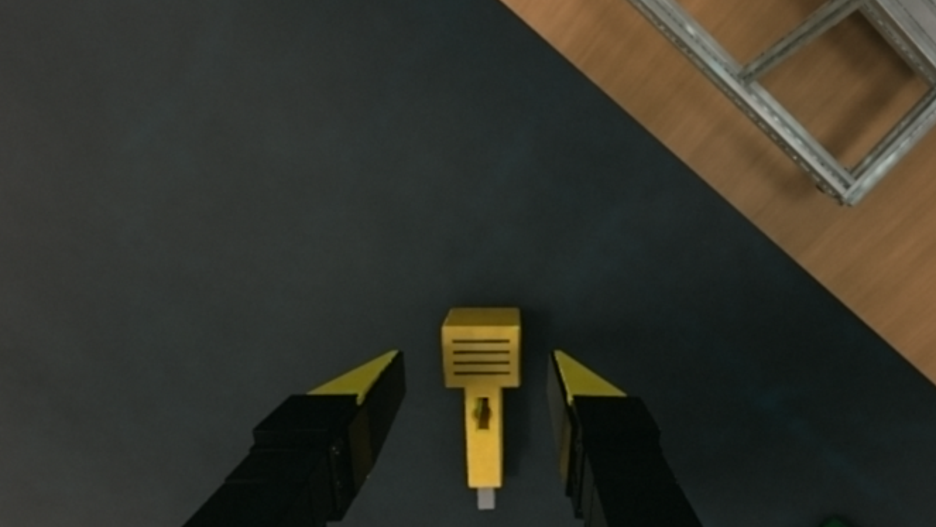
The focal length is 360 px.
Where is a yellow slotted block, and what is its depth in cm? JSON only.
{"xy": [476, 339], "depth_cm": 13.7}
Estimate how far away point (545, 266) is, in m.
0.15
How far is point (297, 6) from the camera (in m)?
0.13
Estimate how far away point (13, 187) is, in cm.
14.4
